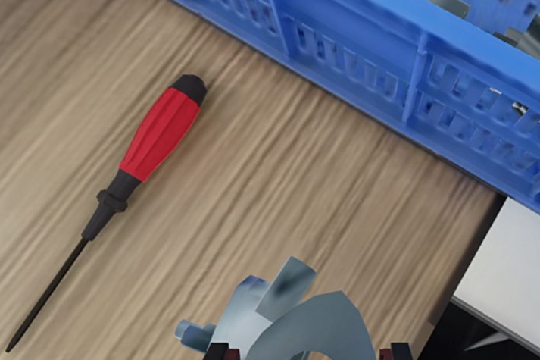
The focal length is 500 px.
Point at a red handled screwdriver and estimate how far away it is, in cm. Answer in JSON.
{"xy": [168, 108], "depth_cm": 32.6}
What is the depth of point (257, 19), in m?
0.343
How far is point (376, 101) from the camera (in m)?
0.336
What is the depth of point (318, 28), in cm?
29.0
